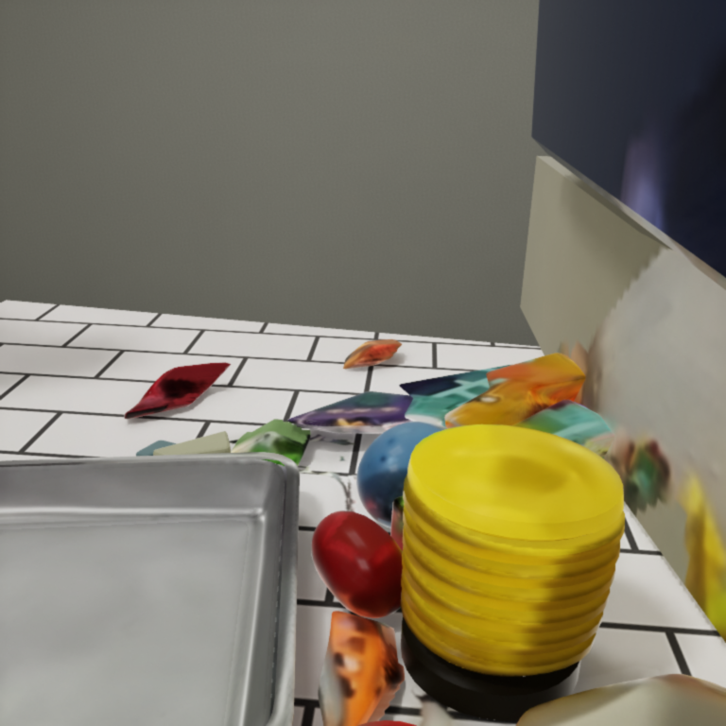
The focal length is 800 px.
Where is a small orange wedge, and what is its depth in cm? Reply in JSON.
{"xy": [376, 353], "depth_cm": 70.8}
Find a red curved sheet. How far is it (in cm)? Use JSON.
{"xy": [181, 379], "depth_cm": 63.1}
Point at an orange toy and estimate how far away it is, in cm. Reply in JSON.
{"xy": [359, 644], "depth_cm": 35.4}
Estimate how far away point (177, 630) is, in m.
0.384
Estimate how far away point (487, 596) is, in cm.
32.0
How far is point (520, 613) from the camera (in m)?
0.324
